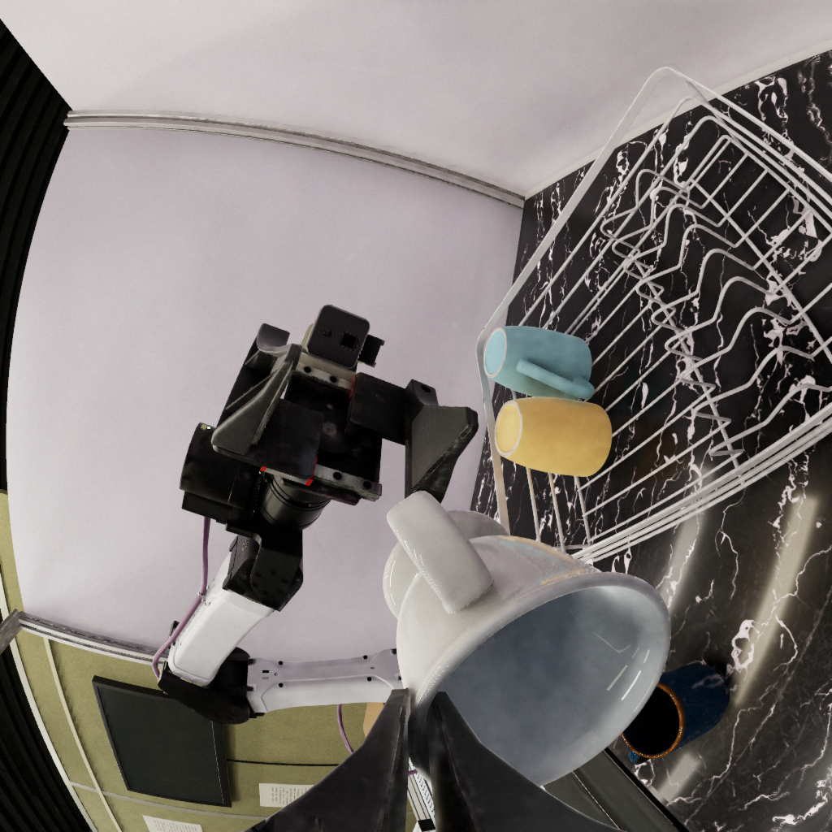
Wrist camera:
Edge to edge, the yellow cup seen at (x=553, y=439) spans 7 centimeters.
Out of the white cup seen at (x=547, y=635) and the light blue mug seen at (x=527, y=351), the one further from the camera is the light blue mug.
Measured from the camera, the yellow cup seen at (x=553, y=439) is 39 centimeters away.
